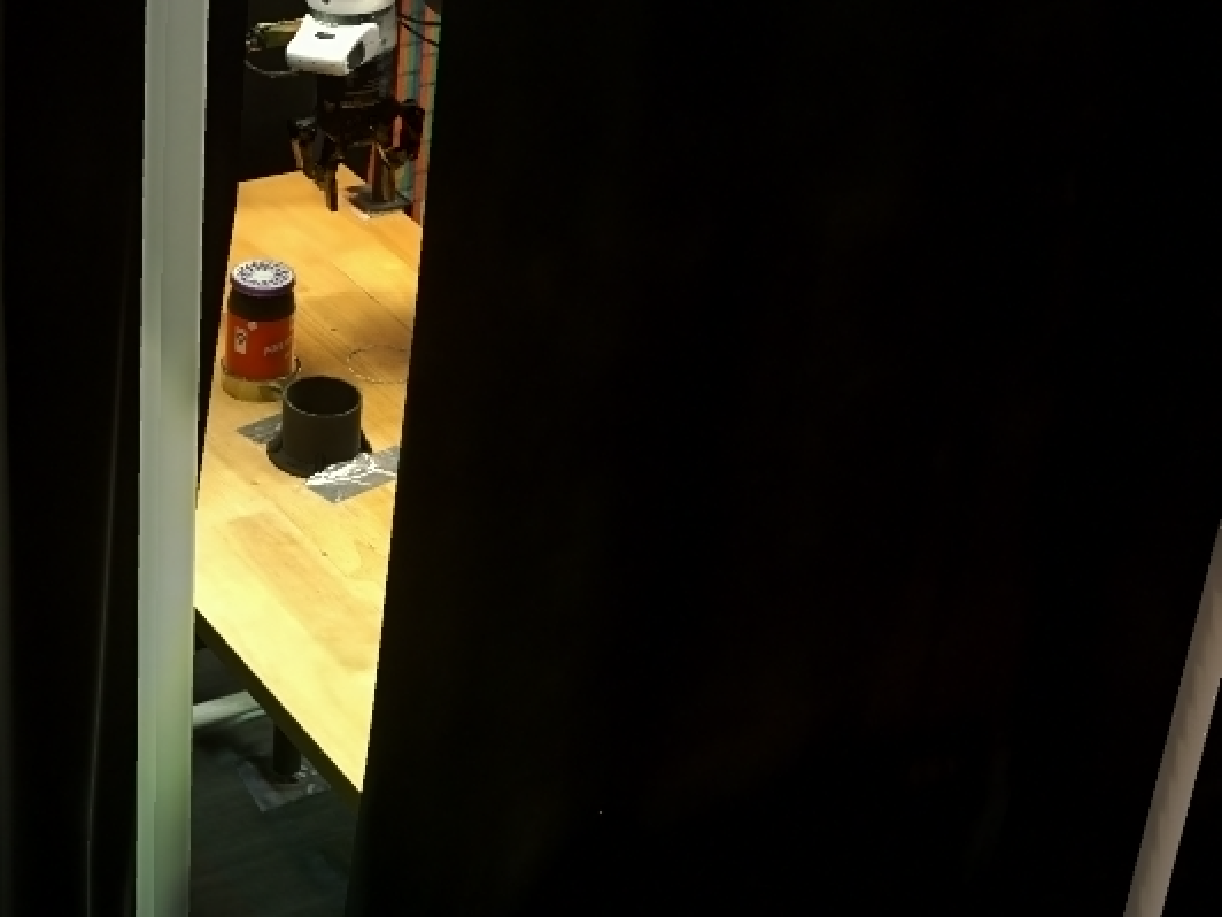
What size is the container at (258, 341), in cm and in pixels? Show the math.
Actual size ≈ 7.3 cm
Edges: (225, 333), (296, 333)
Size in the image = 296 - 225 = 71 px
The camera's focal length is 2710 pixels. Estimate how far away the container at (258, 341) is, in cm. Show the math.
Distance from the camera = focal length · actual size / size in the image = 2710 · 7.3 / 71 = 278.6 cm
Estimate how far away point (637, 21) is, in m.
1.79
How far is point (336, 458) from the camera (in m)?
2.68
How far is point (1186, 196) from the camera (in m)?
2.22
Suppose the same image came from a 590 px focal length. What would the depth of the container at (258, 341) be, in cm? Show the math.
Distance from the camera = focal length · actual size / size in the image = 590 · 7.3 / 71 = 60.7 cm
